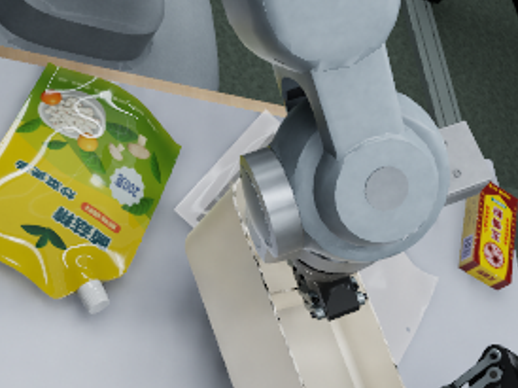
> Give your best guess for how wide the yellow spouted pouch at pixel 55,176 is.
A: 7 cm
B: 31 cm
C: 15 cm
C
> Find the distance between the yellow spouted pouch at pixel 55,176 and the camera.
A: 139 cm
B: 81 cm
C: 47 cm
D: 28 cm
B
